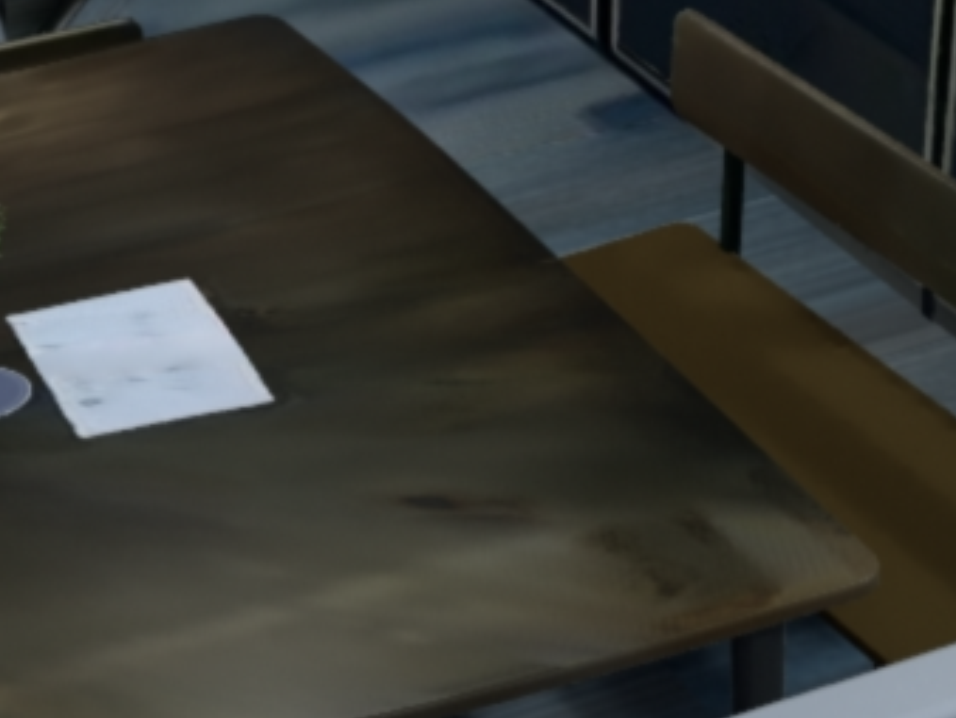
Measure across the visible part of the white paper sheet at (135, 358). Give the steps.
Real size ≈ 22.3 cm
Edge pixels: (42, 377), (234, 339)
Apparent size = √((234 − 42)² + (377 − 339)²) = 196 px
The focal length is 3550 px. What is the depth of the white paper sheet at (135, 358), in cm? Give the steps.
Depth = focal length × real size ÷ apparent size = 3550 × 22.3 ÷ 196 = 403.9 cm
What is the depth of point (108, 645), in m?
3.517
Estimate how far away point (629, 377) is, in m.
3.897
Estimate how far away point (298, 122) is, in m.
4.426
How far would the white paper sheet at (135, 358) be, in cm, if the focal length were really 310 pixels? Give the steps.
Depth = focal length × real size ÷ apparent size = 310 × 22.3 ÷ 196 = 35.3 cm
